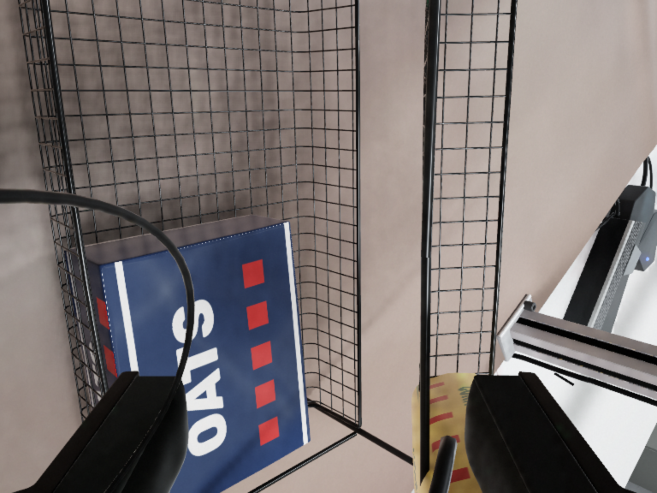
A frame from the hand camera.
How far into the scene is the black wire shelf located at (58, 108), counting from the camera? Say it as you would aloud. two hundred thirty-three millimetres
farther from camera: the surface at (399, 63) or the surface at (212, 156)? the surface at (399, 63)
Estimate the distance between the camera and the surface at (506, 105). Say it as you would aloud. two hundred seventy-three millimetres
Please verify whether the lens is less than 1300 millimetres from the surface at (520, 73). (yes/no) yes
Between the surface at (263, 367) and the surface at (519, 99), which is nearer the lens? the surface at (263, 367)
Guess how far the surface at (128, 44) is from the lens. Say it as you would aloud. three hundred ten millimetres
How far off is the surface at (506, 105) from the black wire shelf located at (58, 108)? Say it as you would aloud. two hundred eight millimetres
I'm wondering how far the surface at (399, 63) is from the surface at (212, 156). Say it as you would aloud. one hundred ninety-five millimetres
